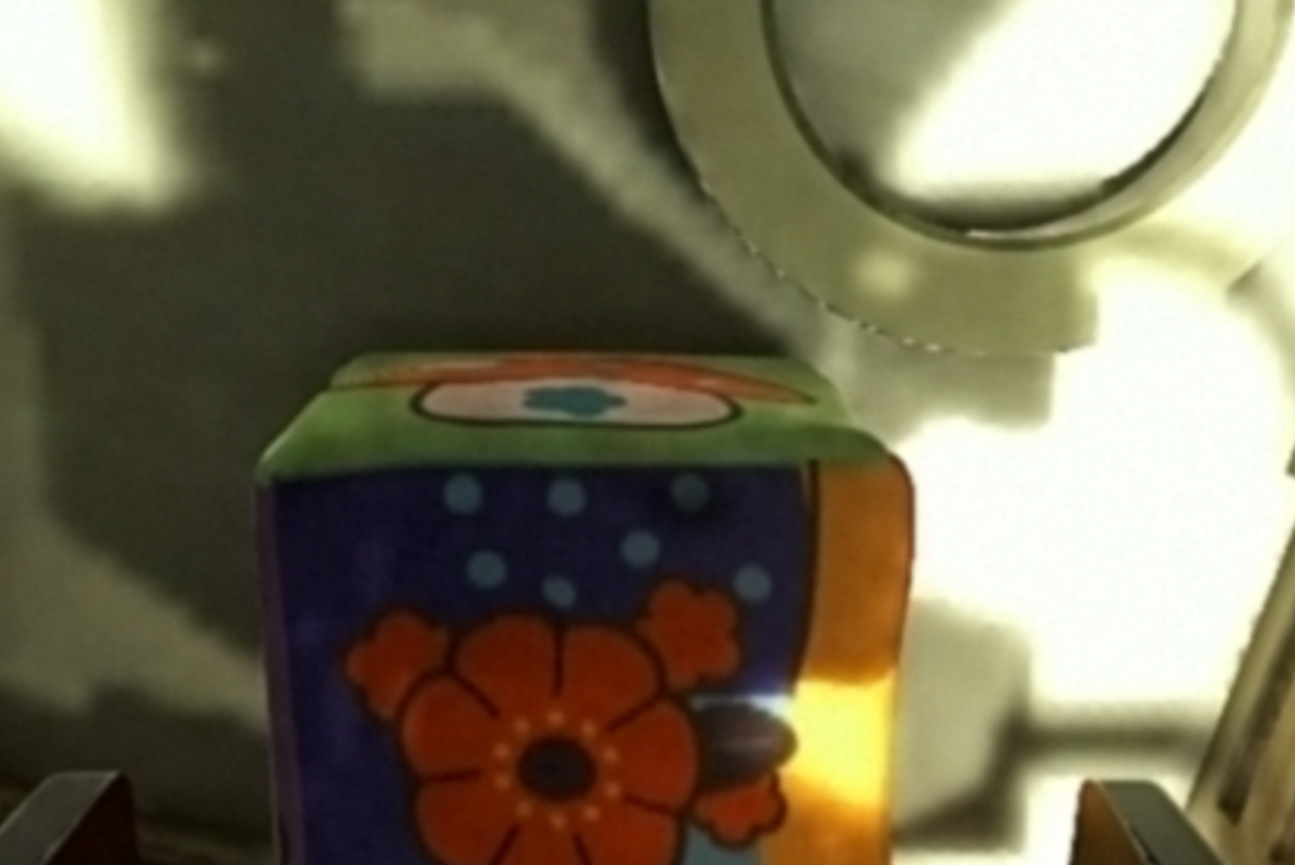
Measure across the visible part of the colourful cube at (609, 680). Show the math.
Real size ≈ 7.8 cm
Edges: (264, 680), (895, 680)
Size in the image = 895 − 264 = 631 px
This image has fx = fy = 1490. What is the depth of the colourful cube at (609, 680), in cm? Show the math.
Depth = focal length × real size ÷ size in the image = 1490 × 7.8 ÷ 631 = 18.4 cm
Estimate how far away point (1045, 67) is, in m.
0.241
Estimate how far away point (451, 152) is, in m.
0.244
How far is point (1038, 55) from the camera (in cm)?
24.1
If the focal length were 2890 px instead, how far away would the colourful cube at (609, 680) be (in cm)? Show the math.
Depth = focal length × real size ÷ size in the image = 2890 × 7.8 ÷ 631 = 35.7 cm
